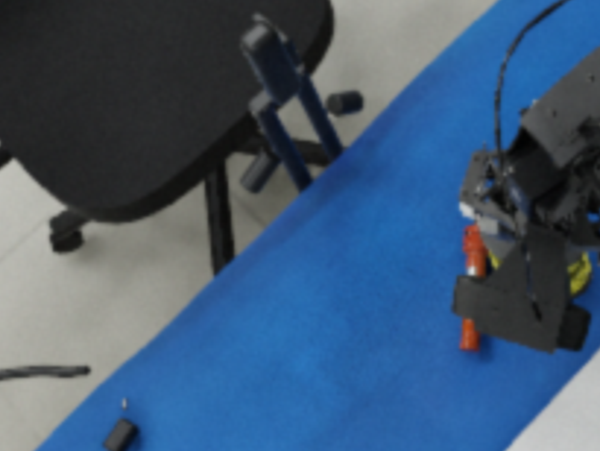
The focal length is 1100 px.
**Question:** does pixel (411,367) exceed 2000 mm in distance from the camera
Return JSON.
**Answer:** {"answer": false}

**Question:** From this vantage point, how far off is pixel (472,399), in mm? Return JSON.
**Answer:** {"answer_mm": 963}

**Question:** Give me the direct distance from pixel (411,367) to pixel (54,250). Measure in mm. Return JSON.
**Answer:** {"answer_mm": 1079}

**Question:** How much further from the camera does pixel (302,349) appear to be than pixel (469,174), in mm? Return JSON.
**Answer:** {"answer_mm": 194}

